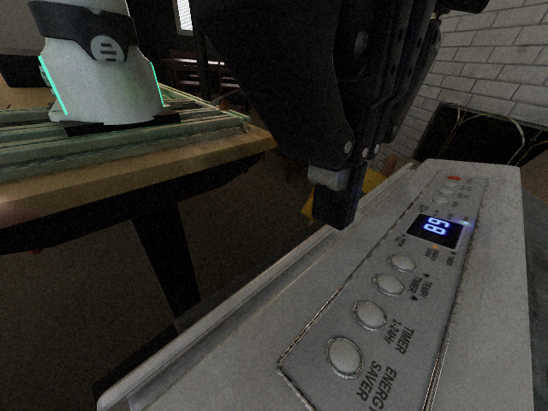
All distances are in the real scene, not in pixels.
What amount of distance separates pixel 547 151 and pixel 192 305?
124.4cm

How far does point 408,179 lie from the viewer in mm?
252

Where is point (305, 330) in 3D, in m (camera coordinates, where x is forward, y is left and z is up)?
(0.096, -0.015, -0.060)

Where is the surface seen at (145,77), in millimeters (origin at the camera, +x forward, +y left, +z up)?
(344, 222, 220)

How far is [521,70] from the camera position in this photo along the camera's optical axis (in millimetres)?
941

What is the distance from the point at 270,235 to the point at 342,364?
48.31 inches

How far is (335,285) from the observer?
0.119m

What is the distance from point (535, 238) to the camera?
179 millimetres

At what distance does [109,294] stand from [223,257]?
0.527m

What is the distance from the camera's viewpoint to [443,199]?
0.643ft

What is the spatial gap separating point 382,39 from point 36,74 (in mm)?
1104

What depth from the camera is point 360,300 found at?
0.357ft

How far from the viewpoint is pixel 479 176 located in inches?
9.55

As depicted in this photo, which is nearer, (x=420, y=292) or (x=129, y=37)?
(x=420, y=292)

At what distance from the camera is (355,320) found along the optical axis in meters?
0.099

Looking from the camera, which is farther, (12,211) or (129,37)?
(129,37)

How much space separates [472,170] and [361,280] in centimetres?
26.8

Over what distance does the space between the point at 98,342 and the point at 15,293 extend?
0.513 m

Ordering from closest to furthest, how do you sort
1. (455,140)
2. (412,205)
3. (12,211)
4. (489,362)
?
(489,362) → (412,205) → (12,211) → (455,140)

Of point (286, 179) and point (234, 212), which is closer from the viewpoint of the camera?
point (234, 212)

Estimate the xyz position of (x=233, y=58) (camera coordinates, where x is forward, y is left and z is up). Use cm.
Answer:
(5.2, 1.1, 3.8)

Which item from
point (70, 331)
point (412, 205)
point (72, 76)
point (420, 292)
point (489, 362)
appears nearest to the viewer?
point (489, 362)

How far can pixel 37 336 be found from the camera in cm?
76.9
